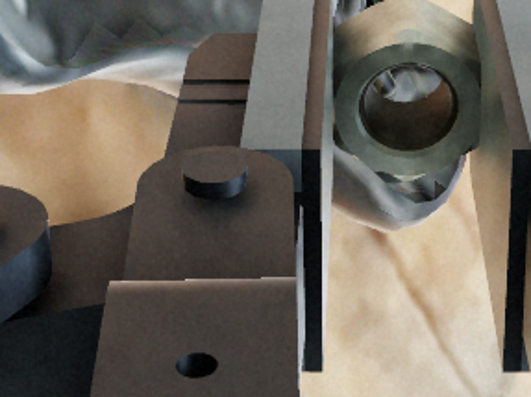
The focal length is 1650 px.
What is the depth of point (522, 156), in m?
0.134
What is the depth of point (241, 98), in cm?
15.0
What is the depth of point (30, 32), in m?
0.350
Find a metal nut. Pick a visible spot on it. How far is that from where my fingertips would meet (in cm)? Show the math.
Where the fingertips would meet: pixel (404, 102), depth ≈ 16.5 cm
Metal nut: pixel (389, 135), depth ≈ 16.5 cm
Ahead = object depth - fingertip depth = 16.5 - 16.5 = 0.0 cm
Right of the fingertips ≈ -0.2 cm
Down from the fingertips ≈ 0.3 cm
Total distance = sqrt(ahead^2 + right^2 + down^2) = sqrt(0.0^2 + (-0.2)^2 + 0.3^2) = 0.4 cm
